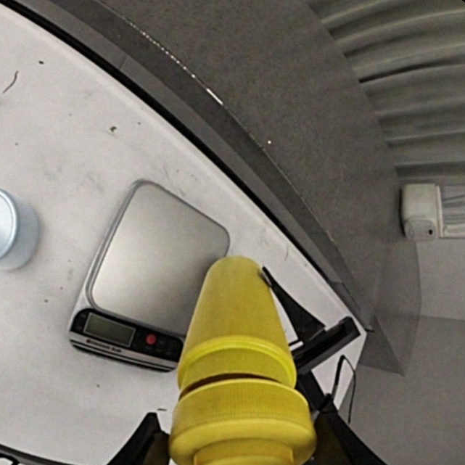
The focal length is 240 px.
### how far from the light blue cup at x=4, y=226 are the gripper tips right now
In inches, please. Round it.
8 inches

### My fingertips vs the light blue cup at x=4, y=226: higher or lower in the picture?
lower

